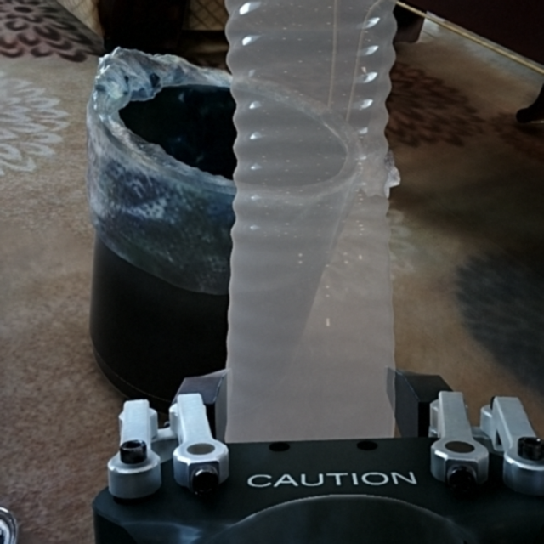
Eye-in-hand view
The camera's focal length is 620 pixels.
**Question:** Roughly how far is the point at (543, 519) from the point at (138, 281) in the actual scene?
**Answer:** About 17.6 inches apart.

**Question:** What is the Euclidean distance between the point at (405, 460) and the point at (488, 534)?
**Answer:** ~1.1 inches

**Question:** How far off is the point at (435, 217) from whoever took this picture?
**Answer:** About 42.0 inches.

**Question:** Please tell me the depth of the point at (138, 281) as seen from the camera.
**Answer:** It's about 20.6 inches away.

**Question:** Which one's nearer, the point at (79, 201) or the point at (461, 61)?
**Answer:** That's the point at (79, 201).

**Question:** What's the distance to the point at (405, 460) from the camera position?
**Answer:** It's 5.2 inches away.

